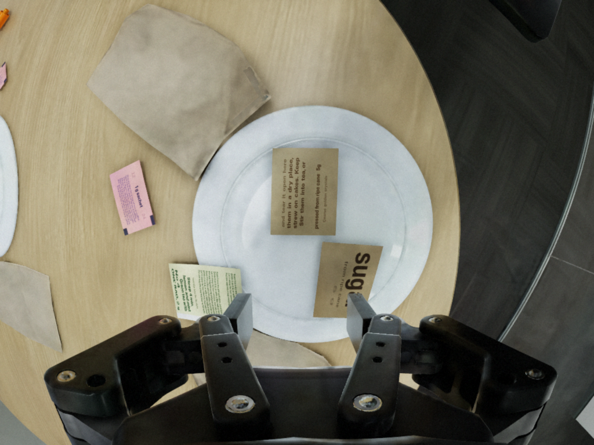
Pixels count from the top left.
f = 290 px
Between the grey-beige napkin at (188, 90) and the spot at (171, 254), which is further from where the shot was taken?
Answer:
spot at (171, 254)
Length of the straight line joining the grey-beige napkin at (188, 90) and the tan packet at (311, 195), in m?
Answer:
0.122
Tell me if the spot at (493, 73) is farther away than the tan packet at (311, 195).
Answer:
yes
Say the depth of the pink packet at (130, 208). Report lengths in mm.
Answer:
206
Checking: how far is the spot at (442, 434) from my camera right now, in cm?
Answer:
4.1
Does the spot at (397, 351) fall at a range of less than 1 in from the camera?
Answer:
no
